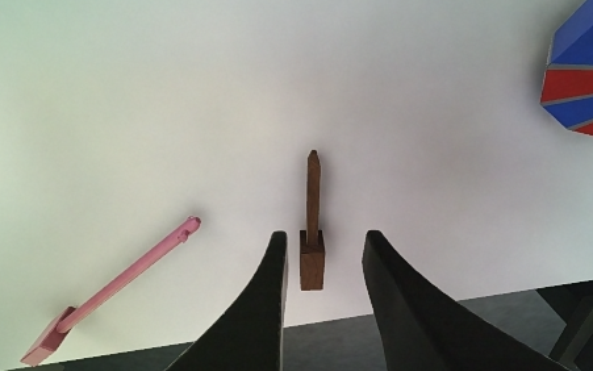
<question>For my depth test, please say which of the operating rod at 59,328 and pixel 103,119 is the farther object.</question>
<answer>The operating rod at 59,328.</answer>
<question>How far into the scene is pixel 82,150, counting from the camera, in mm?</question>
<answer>Around 128mm.</answer>
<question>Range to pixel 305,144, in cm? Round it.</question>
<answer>Around 13cm.</answer>
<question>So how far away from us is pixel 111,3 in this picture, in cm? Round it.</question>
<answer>Around 10cm.</answer>
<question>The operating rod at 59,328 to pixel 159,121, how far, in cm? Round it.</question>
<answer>Around 18cm.</answer>
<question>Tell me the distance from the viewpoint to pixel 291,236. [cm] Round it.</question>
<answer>Around 16cm.</answer>
